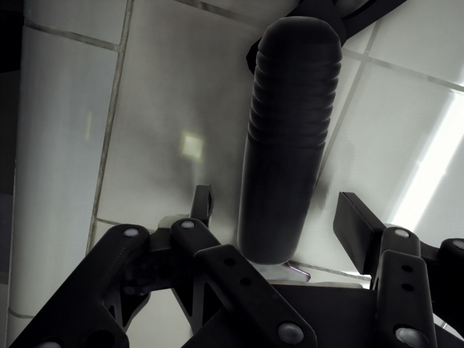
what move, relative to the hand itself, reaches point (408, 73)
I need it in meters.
Travel 0.061 meters to the right, 0.061 meters up and 0.005 meters forward.
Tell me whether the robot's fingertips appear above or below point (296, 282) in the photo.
The robot's fingertips appear above point (296, 282) in the photo.
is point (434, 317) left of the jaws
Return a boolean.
false
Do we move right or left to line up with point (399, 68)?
Right, no doubt.
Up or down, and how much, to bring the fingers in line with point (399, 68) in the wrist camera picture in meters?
Looks like 0.063 meters up.
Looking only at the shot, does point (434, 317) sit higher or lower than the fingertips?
In the shot, point (434, 317) appears lower than the fingertips.
